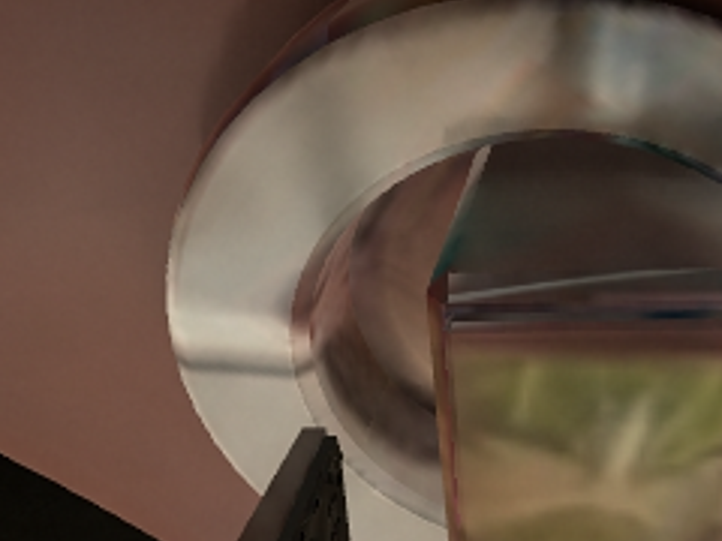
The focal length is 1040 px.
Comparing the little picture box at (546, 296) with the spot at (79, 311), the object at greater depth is the spot at (79, 311).
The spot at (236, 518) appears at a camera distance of 12.0 in.
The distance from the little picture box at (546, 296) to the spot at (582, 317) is 0.3 in.
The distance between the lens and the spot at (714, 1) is 6.4 in.
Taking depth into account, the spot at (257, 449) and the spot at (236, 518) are 3.0 in apart.
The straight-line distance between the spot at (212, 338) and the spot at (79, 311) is 2.5 in.
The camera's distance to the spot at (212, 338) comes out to 8.6 in.
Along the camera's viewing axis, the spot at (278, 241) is 7.9 in out.
